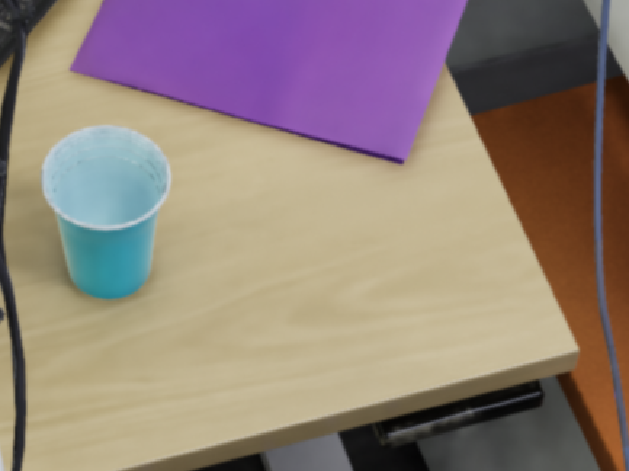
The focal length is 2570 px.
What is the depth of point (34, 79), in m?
2.107
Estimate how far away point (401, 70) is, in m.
2.097
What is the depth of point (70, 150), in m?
1.931
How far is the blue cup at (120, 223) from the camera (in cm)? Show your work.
Real size ≈ 13.3 cm
Endpoints: (89, 127), (141, 286)
Size in pixels = √((141 − 89)² + (286 − 127)²) = 167 px
Depth = focal length × real size ÷ size in pixels = 2570 × 13.3 ÷ 167 = 204.7 cm
